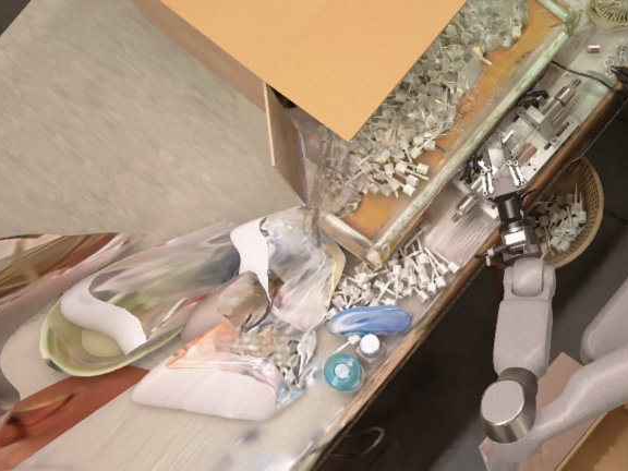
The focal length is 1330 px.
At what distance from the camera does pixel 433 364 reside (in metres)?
3.508

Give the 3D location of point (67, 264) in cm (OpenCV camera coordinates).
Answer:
(-53.7, 6.3, 289.4)

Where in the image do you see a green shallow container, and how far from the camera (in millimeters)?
(57, 340), 2919 millimeters

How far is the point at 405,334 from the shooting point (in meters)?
2.840

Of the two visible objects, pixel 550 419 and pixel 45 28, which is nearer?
pixel 550 419

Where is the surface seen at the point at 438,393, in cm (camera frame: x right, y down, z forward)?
(32.6, 41.1, 349.0)

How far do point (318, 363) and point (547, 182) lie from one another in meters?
0.623

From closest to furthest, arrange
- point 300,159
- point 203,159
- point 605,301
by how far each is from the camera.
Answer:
point 300,159 → point 203,159 → point 605,301

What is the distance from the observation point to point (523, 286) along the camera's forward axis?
2.559 meters

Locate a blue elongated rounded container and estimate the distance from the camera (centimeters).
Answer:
[382,324], 280.5 centimeters

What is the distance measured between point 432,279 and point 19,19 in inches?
46.09

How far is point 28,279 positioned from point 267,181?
22.25 inches

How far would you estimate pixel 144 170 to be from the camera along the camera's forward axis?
3.019 meters

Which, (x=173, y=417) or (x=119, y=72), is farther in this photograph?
(x=119, y=72)

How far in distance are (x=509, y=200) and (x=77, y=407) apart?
3.444 feet

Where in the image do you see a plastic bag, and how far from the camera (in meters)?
[291,275], 2.798 meters

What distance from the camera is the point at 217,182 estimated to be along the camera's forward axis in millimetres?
2984

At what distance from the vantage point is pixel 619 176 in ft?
11.592

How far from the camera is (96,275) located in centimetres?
285.5

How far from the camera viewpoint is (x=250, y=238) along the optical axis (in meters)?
2.793
